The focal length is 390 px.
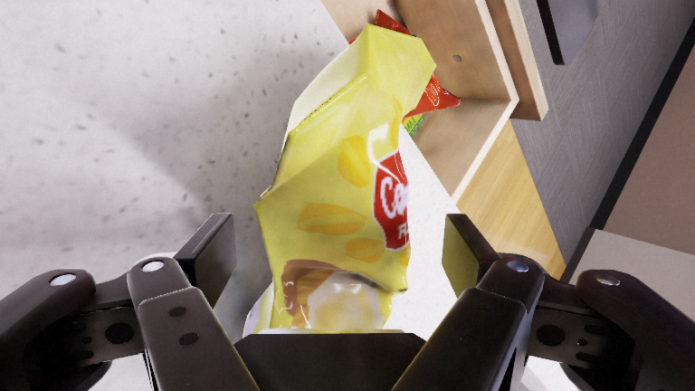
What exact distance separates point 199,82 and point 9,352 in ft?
0.330

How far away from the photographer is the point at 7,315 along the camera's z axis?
0.250ft

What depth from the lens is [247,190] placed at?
0.541ft

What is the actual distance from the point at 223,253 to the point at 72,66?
0.240 feet

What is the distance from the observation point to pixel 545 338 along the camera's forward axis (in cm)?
9.2

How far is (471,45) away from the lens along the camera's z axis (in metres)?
0.378

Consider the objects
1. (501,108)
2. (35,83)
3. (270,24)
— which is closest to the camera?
(35,83)

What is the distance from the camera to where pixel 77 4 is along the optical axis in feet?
0.376

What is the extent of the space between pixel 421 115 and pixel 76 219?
1.168 ft

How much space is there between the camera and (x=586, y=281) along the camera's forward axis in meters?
0.089

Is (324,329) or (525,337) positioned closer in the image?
(525,337)

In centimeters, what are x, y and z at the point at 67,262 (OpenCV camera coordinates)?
(-9.4, 2.3, 12.9)

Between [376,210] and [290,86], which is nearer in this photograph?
[376,210]

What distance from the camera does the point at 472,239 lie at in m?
0.116

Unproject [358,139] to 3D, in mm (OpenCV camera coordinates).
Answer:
(4, -18, 123)

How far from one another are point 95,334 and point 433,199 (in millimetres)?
202

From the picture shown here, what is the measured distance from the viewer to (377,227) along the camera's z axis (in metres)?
0.140
